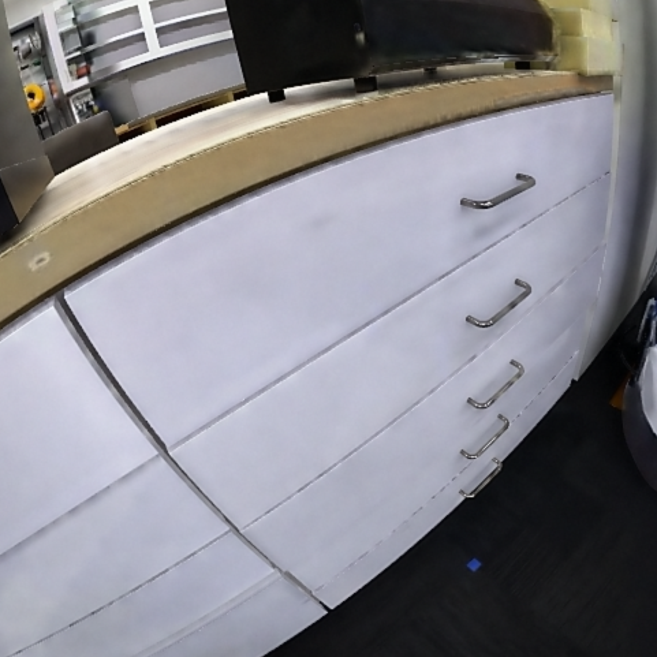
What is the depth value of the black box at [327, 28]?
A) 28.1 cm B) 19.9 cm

A)

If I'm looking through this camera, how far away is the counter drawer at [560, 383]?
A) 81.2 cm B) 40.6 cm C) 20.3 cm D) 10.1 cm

A)

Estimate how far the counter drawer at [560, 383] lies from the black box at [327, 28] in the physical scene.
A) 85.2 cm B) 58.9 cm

A)

